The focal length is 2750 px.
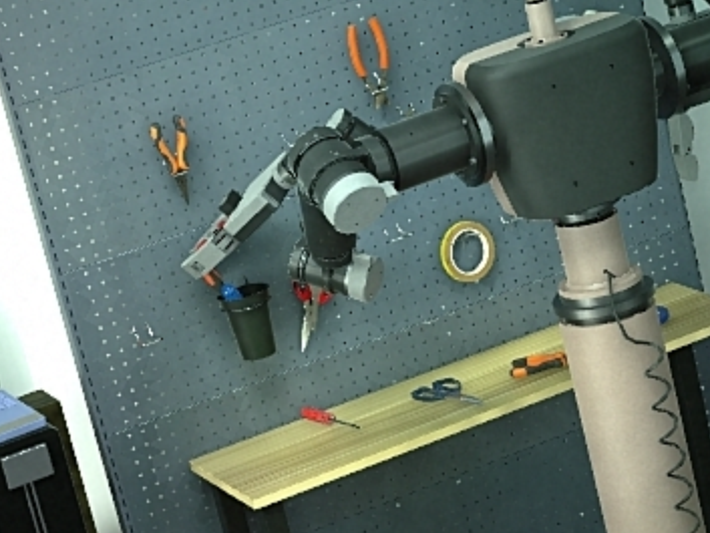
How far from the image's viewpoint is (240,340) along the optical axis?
186.32 inches

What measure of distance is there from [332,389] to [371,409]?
93 millimetres

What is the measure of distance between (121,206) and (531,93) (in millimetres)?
866

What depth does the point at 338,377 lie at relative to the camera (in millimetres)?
4909

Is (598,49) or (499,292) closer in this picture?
(598,49)

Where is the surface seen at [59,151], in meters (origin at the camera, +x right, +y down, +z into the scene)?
(-0.499, -0.194, 4.635)

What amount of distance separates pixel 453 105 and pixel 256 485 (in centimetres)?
81.0

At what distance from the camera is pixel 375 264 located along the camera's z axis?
14.264ft

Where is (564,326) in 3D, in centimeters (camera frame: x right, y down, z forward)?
(33.1, 9.6, 435.9)

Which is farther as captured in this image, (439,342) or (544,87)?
(439,342)

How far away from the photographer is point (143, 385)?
4.76 m

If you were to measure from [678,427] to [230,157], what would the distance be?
3.052 feet

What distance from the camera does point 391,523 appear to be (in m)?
5.00

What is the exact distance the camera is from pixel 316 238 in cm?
427.8

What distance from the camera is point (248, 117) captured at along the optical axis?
476.1 centimetres

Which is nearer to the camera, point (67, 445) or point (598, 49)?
point (598, 49)

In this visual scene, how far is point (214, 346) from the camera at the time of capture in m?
4.80
